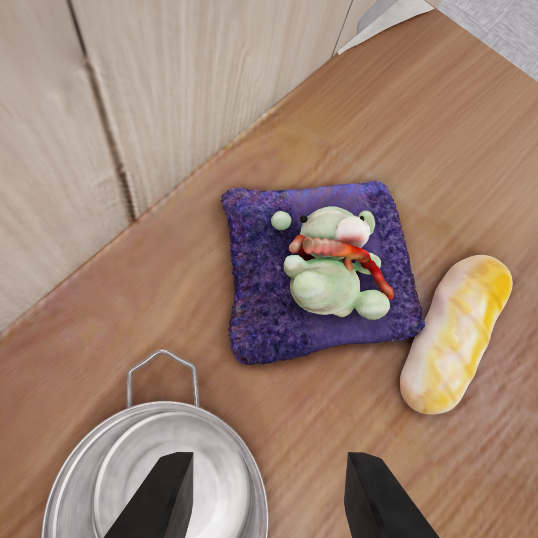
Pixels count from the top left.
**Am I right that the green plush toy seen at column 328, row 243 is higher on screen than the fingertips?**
Yes.

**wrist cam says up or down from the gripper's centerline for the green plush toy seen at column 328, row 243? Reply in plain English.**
Move up in the image.

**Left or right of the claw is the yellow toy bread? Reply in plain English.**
I'd say right.

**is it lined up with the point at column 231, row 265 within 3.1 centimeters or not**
no

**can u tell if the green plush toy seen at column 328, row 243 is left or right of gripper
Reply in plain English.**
Confirmed: right.

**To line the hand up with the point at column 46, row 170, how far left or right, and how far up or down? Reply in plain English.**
Adjust 9.6 centimeters left and 10.0 centimeters up.

